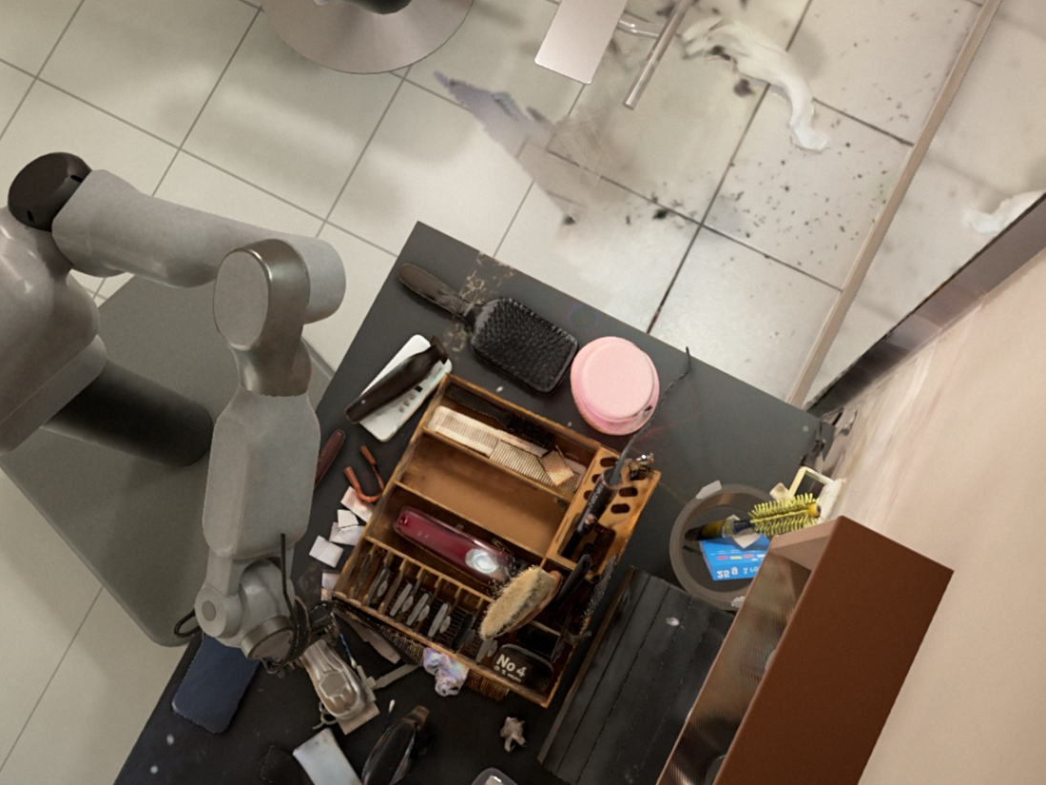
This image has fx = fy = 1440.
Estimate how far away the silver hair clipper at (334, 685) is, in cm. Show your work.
Real size ≈ 6.2 cm
Opposite edges: (319, 695), (362, 668)
Apparent size = √((362 - 319)² + (695 - 668)²) = 51 px
Distance = focal length × real size / apparent size = 1440 × 6.2 / 51 = 175.1 cm
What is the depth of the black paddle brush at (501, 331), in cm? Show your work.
Real size ≈ 26.3 cm
Opposite edges: (400, 268), (566, 372)
Apparent size = √((566 - 400)² + (372 - 268)²) = 196 px
Distance = focal length × real size / apparent size = 1440 × 26.3 / 196 = 193.2 cm
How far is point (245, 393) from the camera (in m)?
1.47
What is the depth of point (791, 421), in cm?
191.6
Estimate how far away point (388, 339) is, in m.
1.94
